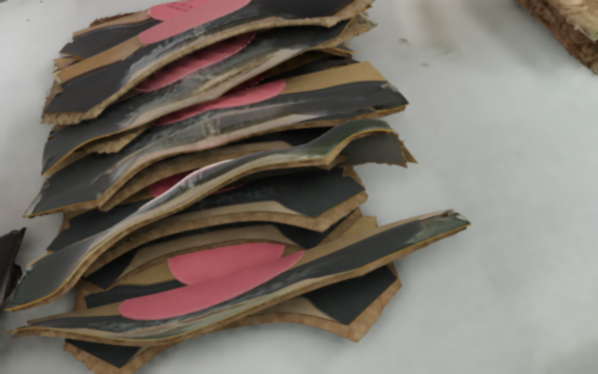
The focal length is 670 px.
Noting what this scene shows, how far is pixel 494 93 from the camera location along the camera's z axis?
2.386 ft

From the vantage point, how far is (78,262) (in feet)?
1.750

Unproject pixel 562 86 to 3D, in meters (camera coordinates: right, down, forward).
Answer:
(0.284, -0.109, 0.723)

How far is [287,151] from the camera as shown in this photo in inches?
22.27

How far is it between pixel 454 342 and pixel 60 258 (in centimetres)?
35.7

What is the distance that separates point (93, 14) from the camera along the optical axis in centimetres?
85.3

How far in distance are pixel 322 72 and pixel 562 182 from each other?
0.264 m

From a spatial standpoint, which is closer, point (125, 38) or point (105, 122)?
point (105, 122)

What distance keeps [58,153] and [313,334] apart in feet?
0.960

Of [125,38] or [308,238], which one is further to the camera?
[125,38]

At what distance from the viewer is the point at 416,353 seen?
59.0 centimetres

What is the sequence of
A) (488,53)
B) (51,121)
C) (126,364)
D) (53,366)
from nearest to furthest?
(126,364) → (53,366) → (51,121) → (488,53)

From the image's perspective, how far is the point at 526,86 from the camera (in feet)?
2.389

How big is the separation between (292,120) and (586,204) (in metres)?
0.297

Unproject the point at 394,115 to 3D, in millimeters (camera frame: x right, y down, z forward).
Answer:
(104, -78, 725)

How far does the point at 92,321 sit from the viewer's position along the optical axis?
571mm

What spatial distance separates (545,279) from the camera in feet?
2.014
